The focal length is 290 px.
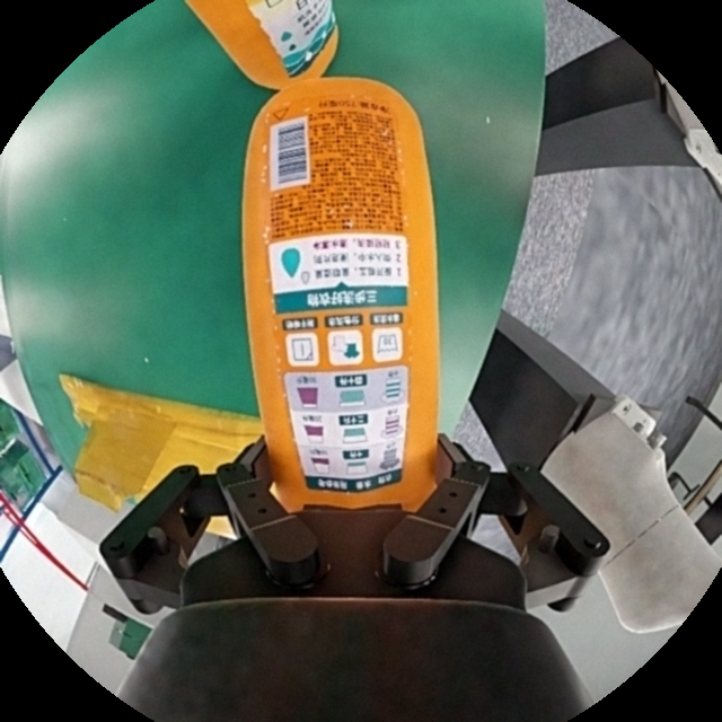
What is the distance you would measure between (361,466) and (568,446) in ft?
0.87

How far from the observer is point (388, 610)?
2.2 centimetres

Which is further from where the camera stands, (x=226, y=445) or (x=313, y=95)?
(x=226, y=445)

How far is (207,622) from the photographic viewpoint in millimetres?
19

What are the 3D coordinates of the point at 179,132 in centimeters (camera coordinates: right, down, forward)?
(-17.3, -21.8, 17.1)

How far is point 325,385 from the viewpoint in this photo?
3.98 inches

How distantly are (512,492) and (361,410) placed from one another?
6.7 centimetres

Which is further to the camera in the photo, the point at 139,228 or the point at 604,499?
the point at 139,228

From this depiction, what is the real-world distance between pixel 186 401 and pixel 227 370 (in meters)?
0.08

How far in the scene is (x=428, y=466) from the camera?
12.3cm

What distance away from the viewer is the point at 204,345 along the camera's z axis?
10.74 inches

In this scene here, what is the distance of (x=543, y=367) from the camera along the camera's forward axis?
31.2 centimetres

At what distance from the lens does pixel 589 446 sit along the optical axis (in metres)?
0.22

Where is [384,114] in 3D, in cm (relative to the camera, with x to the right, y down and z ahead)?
(0.9, -10.0, 8.6)

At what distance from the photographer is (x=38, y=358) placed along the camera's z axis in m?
0.27

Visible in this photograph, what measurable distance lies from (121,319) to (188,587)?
340mm

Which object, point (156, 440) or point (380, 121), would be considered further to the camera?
point (156, 440)
